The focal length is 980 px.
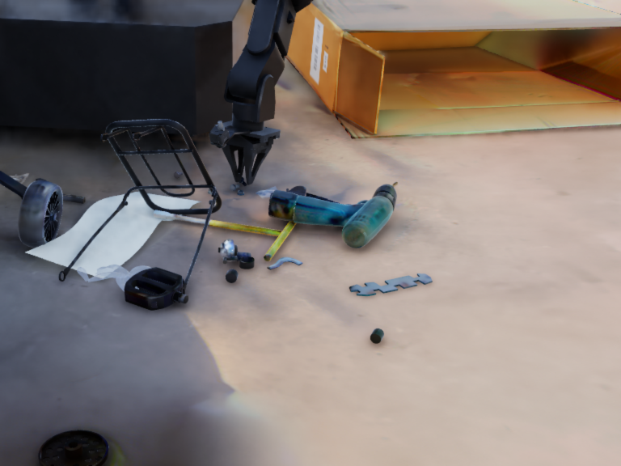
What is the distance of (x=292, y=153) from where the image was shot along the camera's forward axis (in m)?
1.94

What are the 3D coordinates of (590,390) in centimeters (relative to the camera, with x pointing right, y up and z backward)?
(34.9, -19.6, -122.3)

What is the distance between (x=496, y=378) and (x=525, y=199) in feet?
1.96

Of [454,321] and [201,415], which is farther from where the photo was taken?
[454,321]

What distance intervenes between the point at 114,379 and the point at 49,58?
84.4cm

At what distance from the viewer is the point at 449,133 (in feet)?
6.77

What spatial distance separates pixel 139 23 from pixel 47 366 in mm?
803

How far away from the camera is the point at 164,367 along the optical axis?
4.060ft

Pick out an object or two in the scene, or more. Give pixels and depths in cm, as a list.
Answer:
- loose black pedal [157,281]: 139.4 cm
- teal cordless drill [289,207]: 160.5 cm
- silver multi wrench [375,287]: 144.0 cm
- black hub disc [74,449]: 106.1 cm

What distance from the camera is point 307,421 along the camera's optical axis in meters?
1.15

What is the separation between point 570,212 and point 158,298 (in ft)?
2.51

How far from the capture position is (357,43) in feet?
6.65

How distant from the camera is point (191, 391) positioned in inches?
46.92

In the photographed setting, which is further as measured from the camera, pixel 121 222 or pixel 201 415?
pixel 121 222

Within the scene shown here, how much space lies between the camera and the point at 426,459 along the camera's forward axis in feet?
3.58

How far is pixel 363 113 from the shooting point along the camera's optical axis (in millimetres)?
2060

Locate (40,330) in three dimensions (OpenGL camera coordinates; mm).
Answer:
(-361, -130, -1308)

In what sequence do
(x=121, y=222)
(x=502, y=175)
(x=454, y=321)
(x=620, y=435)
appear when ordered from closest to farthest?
(x=620, y=435)
(x=454, y=321)
(x=121, y=222)
(x=502, y=175)
